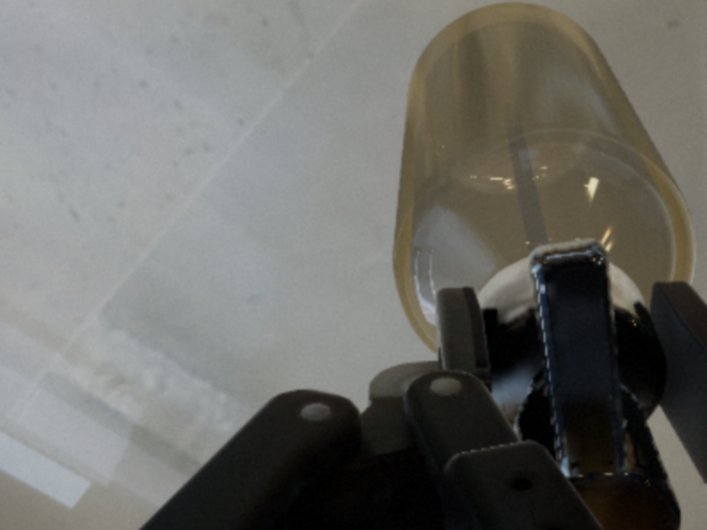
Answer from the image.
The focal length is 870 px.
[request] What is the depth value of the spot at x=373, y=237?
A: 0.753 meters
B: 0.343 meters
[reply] B
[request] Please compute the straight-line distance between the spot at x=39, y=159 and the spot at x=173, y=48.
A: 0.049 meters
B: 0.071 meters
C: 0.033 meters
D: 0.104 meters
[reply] B
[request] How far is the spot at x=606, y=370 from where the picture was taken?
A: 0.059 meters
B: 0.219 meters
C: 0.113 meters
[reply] C
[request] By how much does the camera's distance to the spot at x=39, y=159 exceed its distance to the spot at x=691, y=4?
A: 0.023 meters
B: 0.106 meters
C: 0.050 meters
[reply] C
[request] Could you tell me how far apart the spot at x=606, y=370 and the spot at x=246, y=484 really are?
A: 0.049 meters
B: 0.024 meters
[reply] A
